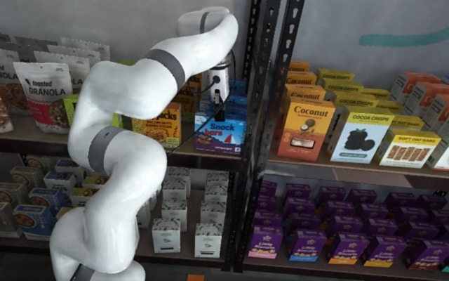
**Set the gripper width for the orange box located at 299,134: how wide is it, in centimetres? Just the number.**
14

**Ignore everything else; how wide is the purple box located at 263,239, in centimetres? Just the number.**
14

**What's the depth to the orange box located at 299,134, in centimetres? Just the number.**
85

